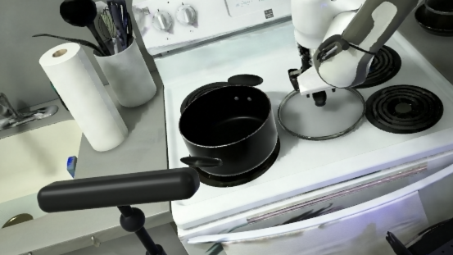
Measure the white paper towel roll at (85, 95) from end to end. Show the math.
Physical size ≈ 29.6 cm
Opposite edges: (55, 46), (116, 145)
Size in pixels = √((116 − 55)² + (145 − 46)²) = 116 px
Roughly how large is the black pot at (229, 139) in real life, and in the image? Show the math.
Physical size ≈ 23.0 cm
Opposite edges: (181, 136), (273, 116)
Size in pixels = √((273 − 181)² + (136 − 116)²) = 94 px
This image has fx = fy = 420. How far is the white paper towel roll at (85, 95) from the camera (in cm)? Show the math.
Depth = focal length × physical size / size in pixels = 420 × 29.6 / 116 = 107.2 cm
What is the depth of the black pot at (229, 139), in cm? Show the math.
Depth = focal length × physical size / size in pixels = 420 × 23.0 / 94 = 102.8 cm
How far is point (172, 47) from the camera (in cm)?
125.8
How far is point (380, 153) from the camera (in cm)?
94.9
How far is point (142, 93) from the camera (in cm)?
126.8
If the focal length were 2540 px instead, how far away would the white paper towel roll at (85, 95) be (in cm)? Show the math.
Depth = focal length × physical size / size in pixels = 2540 × 29.6 / 116 = 648.1 cm
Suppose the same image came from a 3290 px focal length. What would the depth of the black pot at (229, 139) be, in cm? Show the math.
Depth = focal length × physical size / size in pixels = 3290 × 23.0 / 94 = 805.0 cm
